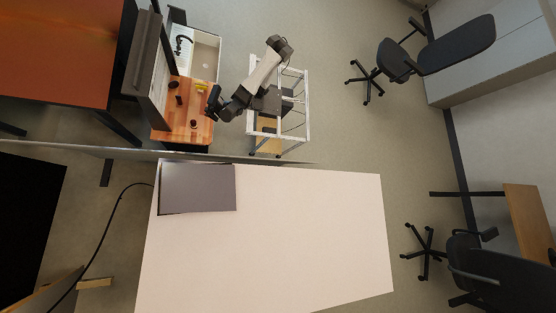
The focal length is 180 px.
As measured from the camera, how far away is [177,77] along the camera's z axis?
101.7 centimetres

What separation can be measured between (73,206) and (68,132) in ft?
1.63

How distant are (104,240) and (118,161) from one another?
52.2 centimetres

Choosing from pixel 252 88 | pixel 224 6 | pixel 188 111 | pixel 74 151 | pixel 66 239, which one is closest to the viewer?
pixel 252 88

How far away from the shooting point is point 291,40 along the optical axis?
83.06 inches

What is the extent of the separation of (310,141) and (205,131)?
3.884 feet

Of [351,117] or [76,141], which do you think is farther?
[351,117]

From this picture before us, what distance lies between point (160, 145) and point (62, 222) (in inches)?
27.99

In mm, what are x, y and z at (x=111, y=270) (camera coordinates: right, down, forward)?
(-1070, 731, 1145)

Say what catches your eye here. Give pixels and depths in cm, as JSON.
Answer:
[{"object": "dark grey rectangular panel", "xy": [217, 192], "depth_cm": 80.5}]

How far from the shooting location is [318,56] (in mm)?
2226

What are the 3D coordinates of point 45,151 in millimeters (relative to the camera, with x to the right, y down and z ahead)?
(-1493, -35, 1146)

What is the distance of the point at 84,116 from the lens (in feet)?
4.12

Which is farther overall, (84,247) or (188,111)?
(84,247)

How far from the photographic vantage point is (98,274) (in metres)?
1.12

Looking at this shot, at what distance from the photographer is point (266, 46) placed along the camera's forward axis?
1.96 metres

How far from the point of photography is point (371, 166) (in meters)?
2.17

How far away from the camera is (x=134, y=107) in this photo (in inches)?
54.23
